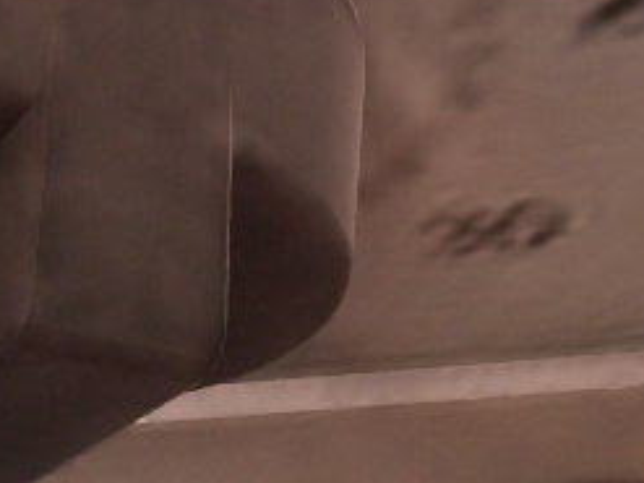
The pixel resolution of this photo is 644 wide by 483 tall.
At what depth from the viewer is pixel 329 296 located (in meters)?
0.067

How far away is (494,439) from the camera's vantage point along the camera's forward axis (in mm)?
127

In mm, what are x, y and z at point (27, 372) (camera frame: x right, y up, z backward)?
(-11, -5, -49)

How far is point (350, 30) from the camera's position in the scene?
66 millimetres

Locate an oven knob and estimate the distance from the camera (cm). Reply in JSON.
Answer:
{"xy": [121, 53], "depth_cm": 5.2}

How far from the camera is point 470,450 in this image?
130mm

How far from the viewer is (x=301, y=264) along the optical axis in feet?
0.209

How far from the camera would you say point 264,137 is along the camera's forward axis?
0.056 meters

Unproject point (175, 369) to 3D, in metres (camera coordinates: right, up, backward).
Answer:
(-0.006, -0.005, -0.050)

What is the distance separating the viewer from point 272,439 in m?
0.125

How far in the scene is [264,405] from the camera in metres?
0.118
